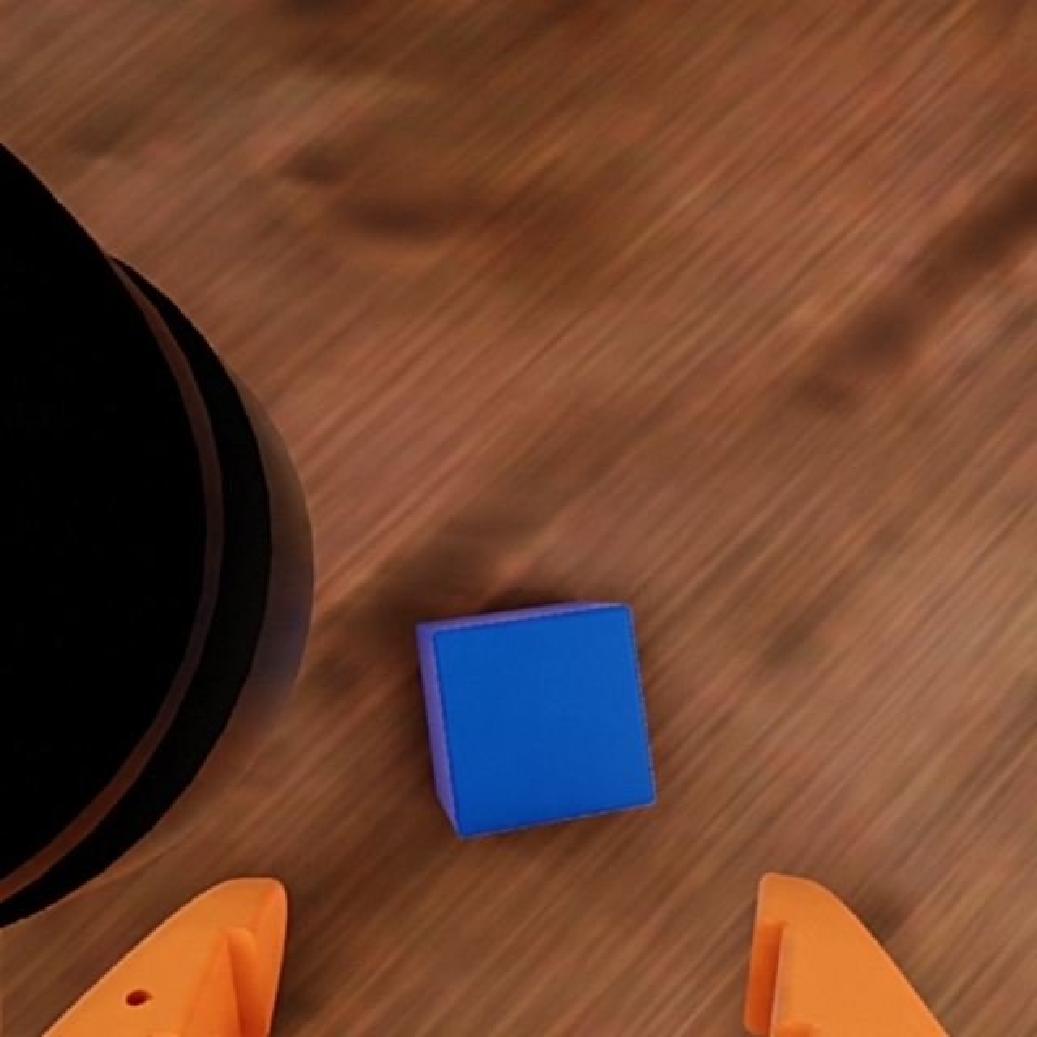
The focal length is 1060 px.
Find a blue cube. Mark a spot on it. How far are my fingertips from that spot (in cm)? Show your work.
Where the fingertips would meet: at (479, 891), depth ~ 8.8 cm
Blue cube: at (501, 760), depth ~ 9.8 cm
Forward = object depth - fingertip depth = 9.8 - 8.8 = 1.0 cm
Right of the fingertips ~ 0.2 cm
Down from the fingertips ~ -0.9 cm
Distance = sqrt(forward**2 + right**2 + down**2) = sqrt(1.0**2 + 0.2**2 + (-0.9)**2) = 1.4 cm
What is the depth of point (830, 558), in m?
0.126
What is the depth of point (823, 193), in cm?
12.9
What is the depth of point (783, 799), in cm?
12.3
